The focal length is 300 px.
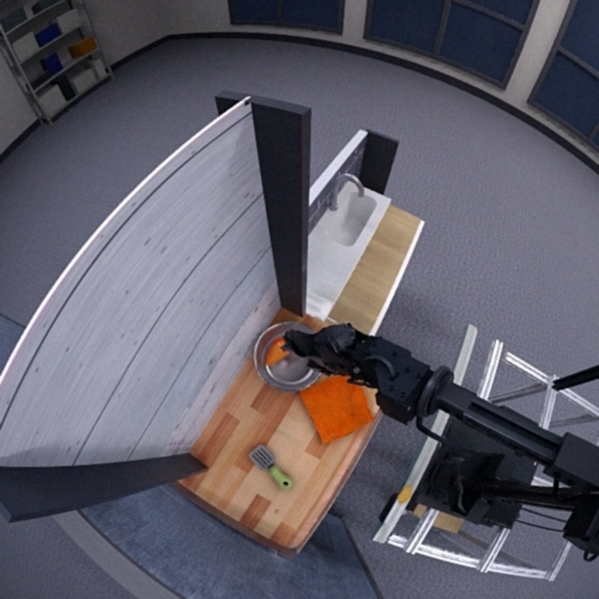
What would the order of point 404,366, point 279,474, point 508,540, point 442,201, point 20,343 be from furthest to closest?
point 442,201, point 508,540, point 279,474, point 404,366, point 20,343

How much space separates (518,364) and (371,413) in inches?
14.58

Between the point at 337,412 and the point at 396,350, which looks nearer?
the point at 396,350

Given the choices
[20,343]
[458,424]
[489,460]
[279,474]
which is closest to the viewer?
[20,343]

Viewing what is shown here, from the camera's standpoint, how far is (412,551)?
368 mm

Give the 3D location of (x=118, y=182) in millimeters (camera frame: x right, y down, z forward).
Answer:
(-1187, -770, 1590)

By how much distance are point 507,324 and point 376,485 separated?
942mm

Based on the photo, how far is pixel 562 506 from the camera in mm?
154

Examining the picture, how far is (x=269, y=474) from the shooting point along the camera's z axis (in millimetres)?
442

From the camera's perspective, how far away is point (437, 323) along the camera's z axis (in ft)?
3.88

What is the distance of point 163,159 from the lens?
65.12 inches

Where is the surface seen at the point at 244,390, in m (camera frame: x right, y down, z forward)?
(-0.097, 0.162, 0.503)

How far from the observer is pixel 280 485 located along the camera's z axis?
1.374ft

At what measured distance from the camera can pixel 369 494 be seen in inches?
35.74

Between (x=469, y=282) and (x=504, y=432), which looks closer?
(x=504, y=432)

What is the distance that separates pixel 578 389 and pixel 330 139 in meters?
2.06

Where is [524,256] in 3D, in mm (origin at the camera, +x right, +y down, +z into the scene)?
(1275, -241, 1333)

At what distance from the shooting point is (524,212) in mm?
1476

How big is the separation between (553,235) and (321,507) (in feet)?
6.75

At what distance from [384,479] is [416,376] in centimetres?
94.8

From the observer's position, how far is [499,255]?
52.51 inches

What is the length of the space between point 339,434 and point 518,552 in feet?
4.33

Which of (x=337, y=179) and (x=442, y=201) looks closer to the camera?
(x=337, y=179)
